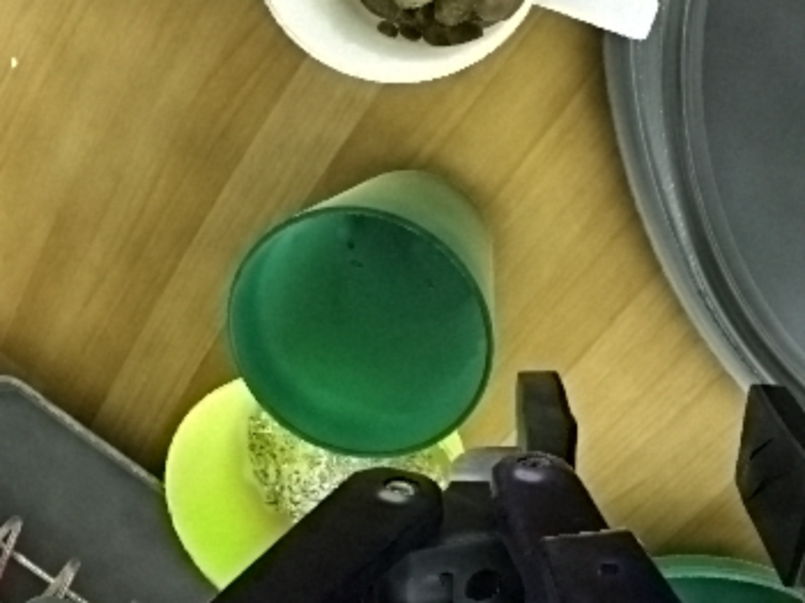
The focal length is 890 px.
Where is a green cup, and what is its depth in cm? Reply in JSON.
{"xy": [353, 341], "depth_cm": 30.2}
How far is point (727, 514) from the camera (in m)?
0.35
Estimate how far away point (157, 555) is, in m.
0.38
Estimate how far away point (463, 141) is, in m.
0.29
